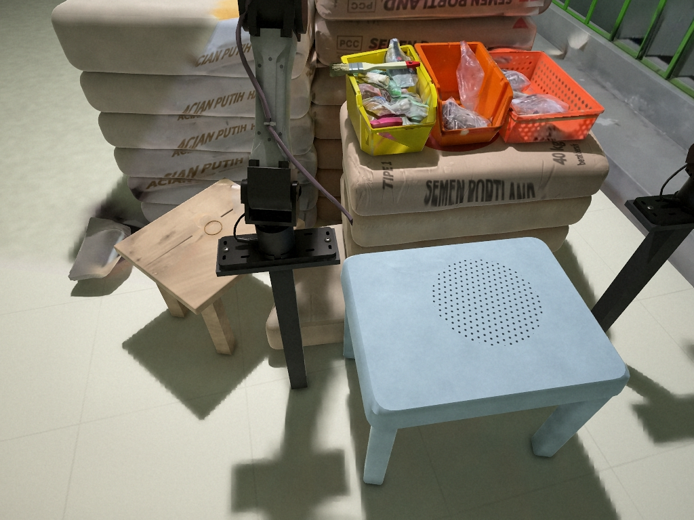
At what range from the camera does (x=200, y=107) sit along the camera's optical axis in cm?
113.1

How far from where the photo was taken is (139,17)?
980 mm

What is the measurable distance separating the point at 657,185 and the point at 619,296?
0.746m

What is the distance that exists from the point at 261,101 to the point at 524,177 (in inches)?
23.79

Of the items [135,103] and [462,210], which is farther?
[135,103]

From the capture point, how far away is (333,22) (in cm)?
105.1

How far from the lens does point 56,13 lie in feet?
3.234

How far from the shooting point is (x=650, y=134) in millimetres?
1722

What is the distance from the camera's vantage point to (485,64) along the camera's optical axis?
0.967m

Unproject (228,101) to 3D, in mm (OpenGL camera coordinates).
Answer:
(-311, 417, -1111)

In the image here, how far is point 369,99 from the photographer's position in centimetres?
89.1

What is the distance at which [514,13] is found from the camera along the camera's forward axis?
107.2cm

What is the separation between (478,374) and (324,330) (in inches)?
19.08

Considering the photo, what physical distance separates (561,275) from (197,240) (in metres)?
0.833

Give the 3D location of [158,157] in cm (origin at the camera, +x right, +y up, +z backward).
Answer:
(-56.0, 30.6, -126.0)

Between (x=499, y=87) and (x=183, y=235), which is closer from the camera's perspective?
(x=499, y=87)

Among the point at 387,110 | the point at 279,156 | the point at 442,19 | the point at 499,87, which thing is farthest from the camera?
the point at 442,19
